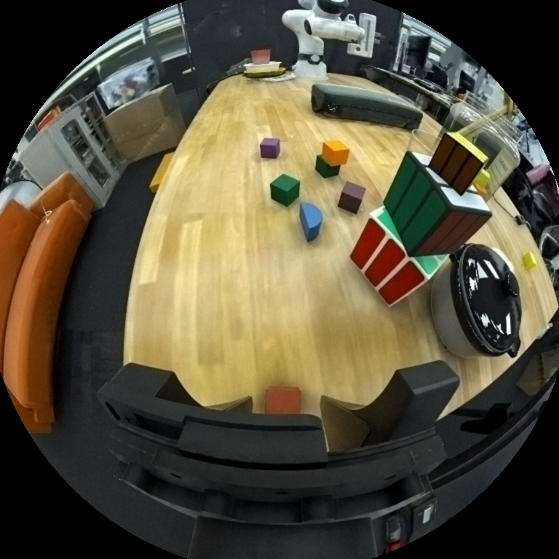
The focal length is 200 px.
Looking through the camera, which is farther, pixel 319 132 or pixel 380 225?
pixel 319 132

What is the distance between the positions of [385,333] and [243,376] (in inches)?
5.36

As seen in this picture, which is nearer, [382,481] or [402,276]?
[382,481]

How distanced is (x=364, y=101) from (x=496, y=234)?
1.310 feet

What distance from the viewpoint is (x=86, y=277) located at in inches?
39.96

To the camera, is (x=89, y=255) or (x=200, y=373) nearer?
(x=200, y=373)

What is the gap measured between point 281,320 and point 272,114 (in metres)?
0.473

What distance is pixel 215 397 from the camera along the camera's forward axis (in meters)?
0.152

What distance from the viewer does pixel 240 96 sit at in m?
0.473

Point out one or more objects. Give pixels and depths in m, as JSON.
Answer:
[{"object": "small orange cube", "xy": [330, 153], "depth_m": 0.216}, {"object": "small dark purple cube", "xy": [353, 193], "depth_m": 0.210}, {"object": "dark green case", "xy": [322, 103], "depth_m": 0.333}, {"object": "puzzle cube", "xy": [419, 214], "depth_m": 0.104}, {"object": "black pot lid", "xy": [493, 283], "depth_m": 0.112}, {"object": "grey pot", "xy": [465, 343], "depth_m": 0.126}]

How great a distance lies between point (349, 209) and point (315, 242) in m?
0.067

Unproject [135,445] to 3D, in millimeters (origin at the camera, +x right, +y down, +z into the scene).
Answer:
(-33, 38, 27)

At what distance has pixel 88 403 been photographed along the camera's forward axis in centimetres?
66.4

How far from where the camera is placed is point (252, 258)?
20.7 cm

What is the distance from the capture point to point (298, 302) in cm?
18.6

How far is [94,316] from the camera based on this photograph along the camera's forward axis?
0.897 meters

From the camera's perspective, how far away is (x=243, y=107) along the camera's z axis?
41.1 cm

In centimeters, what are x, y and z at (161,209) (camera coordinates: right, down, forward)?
(-16.9, -10.1, 24.6)
